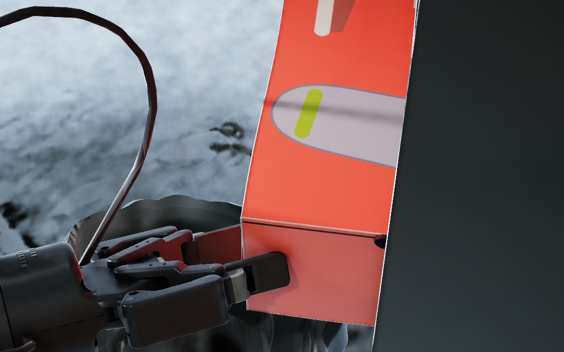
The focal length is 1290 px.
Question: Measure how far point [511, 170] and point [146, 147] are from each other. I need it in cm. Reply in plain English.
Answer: Somewhere around 27.9 cm.

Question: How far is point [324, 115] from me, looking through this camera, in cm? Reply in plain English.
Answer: 79.0 cm from the camera.

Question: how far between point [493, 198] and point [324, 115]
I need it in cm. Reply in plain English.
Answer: ~17.3 cm

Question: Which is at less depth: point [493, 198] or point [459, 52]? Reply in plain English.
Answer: Point [459, 52].

